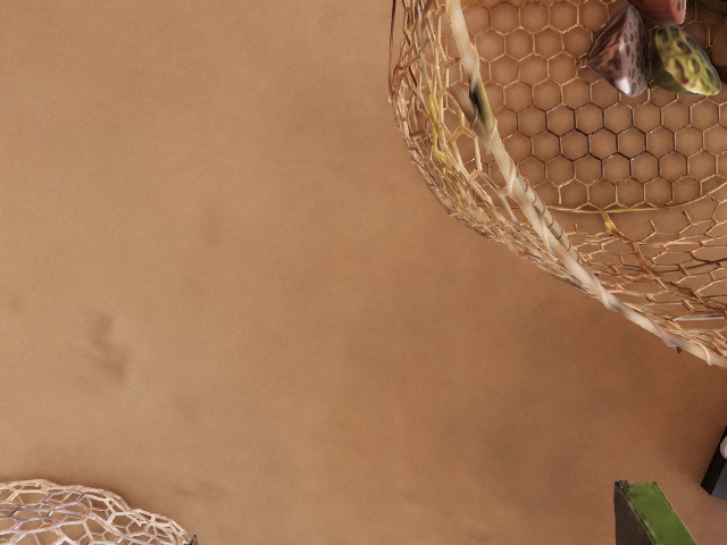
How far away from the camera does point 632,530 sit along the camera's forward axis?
0.132 metres

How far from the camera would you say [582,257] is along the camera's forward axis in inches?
24.49

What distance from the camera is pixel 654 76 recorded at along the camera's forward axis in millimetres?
703

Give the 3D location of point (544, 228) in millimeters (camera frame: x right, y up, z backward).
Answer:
(91, 22, -345)

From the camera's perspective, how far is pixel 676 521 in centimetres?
12.5

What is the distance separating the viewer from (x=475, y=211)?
45.8 centimetres

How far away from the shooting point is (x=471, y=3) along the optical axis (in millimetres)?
718

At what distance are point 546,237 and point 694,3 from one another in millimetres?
520

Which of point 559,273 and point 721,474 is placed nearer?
point 559,273

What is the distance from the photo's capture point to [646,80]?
70.8 centimetres

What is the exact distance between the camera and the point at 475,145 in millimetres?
370

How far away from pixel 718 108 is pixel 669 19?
12.5 centimetres

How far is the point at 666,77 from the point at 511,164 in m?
0.423

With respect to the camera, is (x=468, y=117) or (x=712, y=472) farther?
(x=712, y=472)

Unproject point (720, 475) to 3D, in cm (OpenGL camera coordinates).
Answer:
(40.6, -23.0, -78.1)

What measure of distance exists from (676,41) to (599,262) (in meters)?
0.250

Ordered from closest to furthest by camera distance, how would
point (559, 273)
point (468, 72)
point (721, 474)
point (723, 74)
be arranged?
point (468, 72), point (559, 273), point (723, 74), point (721, 474)
